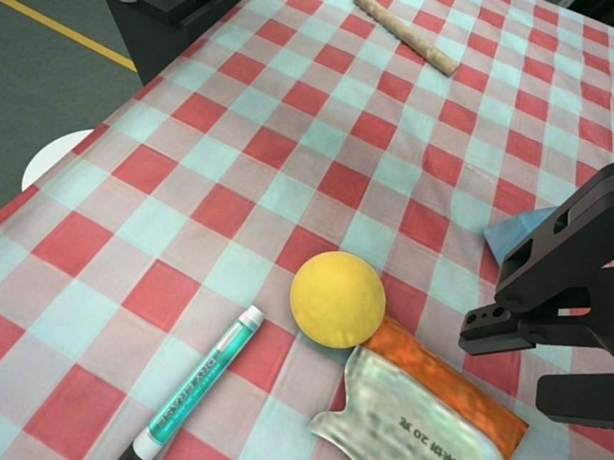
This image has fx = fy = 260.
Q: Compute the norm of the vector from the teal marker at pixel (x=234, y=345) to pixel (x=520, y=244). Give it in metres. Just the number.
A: 0.163
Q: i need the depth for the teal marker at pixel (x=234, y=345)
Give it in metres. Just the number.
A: 0.167
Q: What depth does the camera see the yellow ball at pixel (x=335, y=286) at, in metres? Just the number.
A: 0.151
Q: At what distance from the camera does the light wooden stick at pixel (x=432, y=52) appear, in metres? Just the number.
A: 0.343
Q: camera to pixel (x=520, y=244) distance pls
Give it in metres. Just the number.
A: 0.119
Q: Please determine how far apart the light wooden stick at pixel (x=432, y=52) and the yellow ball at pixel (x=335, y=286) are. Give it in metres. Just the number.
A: 0.351
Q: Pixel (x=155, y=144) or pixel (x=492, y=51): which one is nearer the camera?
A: pixel (x=155, y=144)
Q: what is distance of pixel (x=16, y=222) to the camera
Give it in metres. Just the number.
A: 0.182
